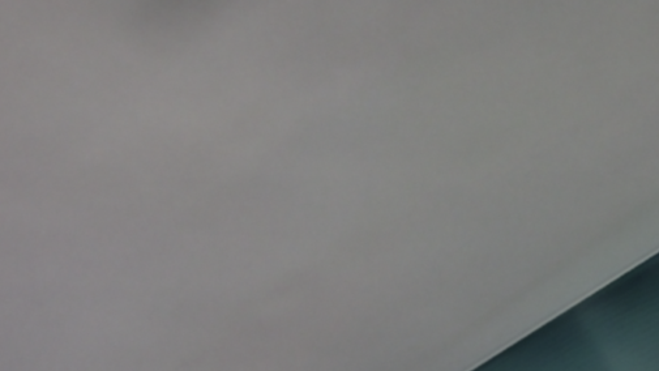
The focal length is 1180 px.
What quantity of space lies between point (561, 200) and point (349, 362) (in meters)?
0.106

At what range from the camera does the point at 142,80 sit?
0.956ft

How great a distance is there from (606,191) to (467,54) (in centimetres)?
11.8

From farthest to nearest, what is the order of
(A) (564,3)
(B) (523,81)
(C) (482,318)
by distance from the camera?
(C) (482,318), (B) (523,81), (A) (564,3)

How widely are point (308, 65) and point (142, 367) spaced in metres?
0.146

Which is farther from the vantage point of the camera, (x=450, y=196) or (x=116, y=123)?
(x=450, y=196)

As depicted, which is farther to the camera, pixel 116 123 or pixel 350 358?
pixel 350 358

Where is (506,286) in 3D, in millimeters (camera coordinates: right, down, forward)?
(68, 39, 459)

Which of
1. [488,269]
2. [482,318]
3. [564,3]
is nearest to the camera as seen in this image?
[564,3]

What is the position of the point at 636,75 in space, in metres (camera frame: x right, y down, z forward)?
(0.096, -0.035, 0.374)

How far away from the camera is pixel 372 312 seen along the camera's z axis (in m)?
0.435

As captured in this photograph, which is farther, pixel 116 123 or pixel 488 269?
pixel 488 269

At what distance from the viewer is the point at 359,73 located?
0.322 m

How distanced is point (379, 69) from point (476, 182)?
81 mm

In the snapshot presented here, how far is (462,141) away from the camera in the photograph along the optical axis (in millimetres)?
367

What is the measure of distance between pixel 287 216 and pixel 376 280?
0.065m

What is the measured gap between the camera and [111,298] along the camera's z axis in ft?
1.194

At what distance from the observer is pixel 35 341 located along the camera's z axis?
36.7 cm

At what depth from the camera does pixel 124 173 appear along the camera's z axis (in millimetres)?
318

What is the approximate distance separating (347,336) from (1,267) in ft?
0.506

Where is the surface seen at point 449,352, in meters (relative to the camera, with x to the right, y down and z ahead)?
(0.049, 0.068, 0.488)

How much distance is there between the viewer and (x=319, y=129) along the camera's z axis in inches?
13.19

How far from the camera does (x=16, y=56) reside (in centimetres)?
26.9
